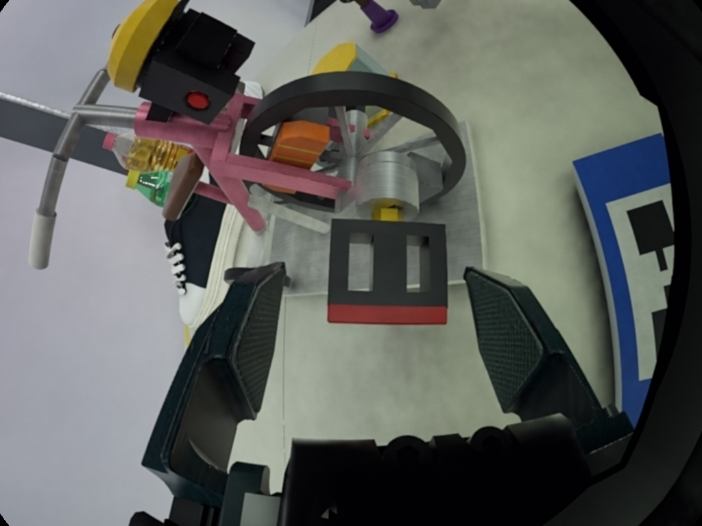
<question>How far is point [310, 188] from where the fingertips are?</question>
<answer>The gap from the gripper tips to point [310, 188] is around 72 millimeters.</answer>
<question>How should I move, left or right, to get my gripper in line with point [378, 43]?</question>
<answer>In the photo, point [378, 43] is found to the right of the gripper.</answer>
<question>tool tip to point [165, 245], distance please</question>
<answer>Distance from the claw tips to point [165, 245] is estimated at 419 millimeters.</answer>
